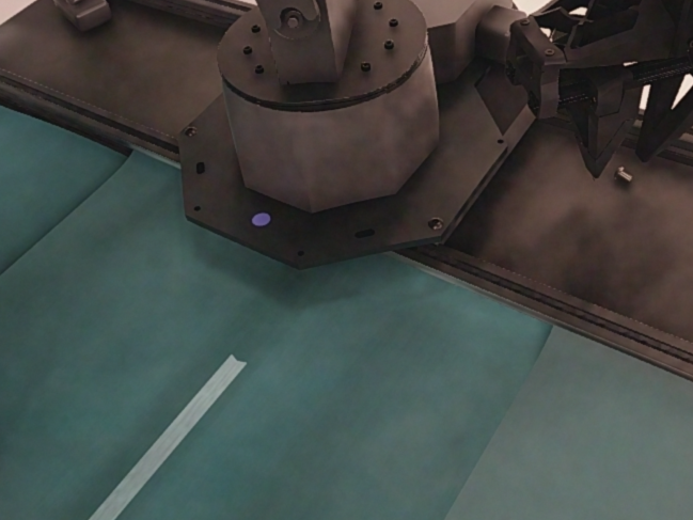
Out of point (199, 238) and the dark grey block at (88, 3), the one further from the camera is the dark grey block at (88, 3).
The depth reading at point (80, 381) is 45.0 cm.
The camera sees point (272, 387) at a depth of 43.2 cm.
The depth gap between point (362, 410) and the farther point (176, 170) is 14.1 cm.
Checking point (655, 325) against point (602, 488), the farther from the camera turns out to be point (655, 325).
